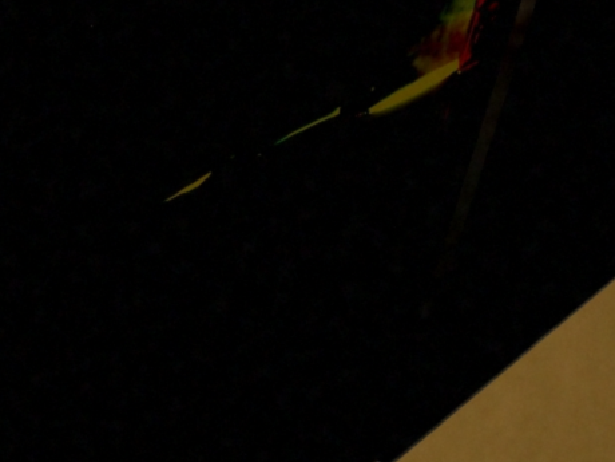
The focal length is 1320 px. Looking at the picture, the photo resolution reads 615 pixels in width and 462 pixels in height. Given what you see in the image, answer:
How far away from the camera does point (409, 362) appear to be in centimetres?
201.9

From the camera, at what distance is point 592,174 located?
223.6cm

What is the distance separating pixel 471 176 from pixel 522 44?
0.21 metres

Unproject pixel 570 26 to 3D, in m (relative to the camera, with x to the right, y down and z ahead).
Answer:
(0.352, -0.274, 1.808)

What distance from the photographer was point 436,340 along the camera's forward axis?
2.02 meters

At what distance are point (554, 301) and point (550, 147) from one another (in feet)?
1.72

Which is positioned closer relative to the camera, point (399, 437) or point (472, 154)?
point (472, 154)

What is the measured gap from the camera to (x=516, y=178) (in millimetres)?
1943

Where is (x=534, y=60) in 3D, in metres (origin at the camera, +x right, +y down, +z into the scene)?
(0.297, -0.223, 1.766)

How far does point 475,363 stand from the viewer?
224.1 cm

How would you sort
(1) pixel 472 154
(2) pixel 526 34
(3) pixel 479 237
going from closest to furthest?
(2) pixel 526 34 < (1) pixel 472 154 < (3) pixel 479 237

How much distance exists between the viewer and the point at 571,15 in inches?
70.55

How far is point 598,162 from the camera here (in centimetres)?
222.6

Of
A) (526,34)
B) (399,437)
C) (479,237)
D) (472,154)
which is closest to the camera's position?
(526,34)

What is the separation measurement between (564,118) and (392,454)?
0.60 m

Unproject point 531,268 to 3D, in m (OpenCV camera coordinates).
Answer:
(0.373, 0.063, 2.224)

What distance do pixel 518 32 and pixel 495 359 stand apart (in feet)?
2.58

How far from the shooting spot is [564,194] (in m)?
2.17

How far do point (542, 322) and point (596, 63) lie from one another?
24.73 inches

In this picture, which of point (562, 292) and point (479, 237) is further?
point (562, 292)

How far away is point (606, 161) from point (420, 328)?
50.6cm

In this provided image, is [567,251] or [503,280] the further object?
[567,251]

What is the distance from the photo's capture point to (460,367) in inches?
86.06
